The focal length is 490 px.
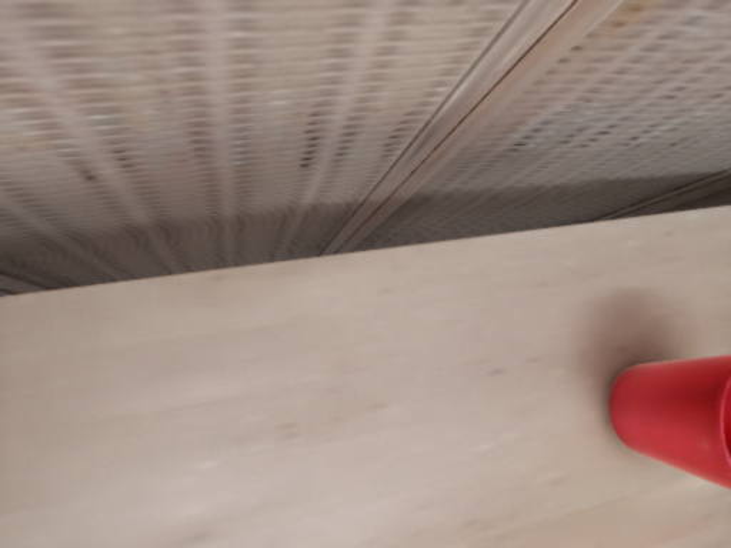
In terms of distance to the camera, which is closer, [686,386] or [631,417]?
[686,386]

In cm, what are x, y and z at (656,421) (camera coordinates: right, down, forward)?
(15.0, 7.6, 25.2)

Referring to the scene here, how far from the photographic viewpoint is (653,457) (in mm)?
269

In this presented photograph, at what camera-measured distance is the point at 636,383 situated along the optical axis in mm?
275

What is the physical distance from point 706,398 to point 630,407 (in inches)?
1.99

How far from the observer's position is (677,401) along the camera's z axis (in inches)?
9.46

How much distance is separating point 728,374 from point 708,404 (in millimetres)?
16

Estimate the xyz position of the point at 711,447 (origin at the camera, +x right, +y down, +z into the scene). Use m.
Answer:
(0.155, 0.078, 0.220)

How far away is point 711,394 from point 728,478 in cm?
3.7

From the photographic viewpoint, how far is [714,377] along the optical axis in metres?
0.23

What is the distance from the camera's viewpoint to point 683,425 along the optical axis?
0.23 m

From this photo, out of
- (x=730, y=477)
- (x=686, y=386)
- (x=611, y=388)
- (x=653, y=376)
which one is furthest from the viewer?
(x=611, y=388)

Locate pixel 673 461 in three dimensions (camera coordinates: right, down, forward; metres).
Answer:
(0.158, 0.096, 0.252)

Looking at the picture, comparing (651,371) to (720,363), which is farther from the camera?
(651,371)

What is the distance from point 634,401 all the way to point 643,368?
2.3 cm

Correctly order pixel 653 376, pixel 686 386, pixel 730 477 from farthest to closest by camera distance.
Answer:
pixel 653 376, pixel 686 386, pixel 730 477

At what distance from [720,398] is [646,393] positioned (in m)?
0.05

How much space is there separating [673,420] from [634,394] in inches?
1.22

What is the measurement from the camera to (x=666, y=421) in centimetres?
24.5

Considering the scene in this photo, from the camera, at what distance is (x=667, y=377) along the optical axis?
10.07 inches

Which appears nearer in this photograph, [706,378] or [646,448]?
[706,378]

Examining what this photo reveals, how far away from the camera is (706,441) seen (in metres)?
0.22

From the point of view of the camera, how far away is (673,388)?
0.25 meters
